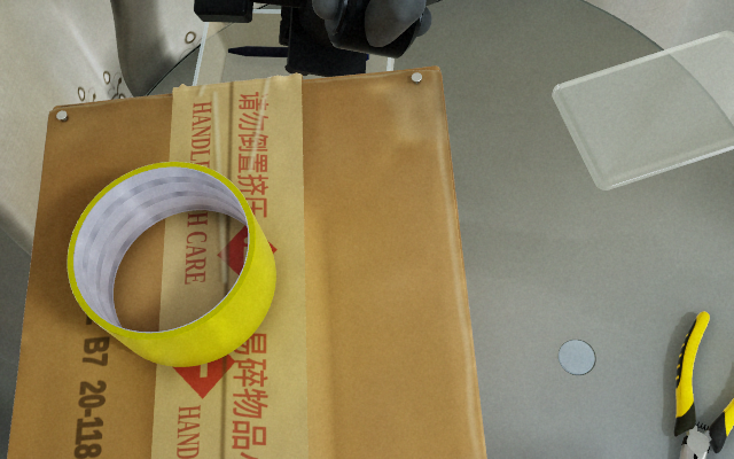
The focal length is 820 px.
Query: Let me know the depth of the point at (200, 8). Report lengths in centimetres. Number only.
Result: 62.0
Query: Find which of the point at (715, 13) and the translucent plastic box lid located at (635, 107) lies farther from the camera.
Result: point at (715, 13)
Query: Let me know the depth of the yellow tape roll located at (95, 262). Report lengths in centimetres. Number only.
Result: 38.2
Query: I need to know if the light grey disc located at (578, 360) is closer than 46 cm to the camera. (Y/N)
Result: N
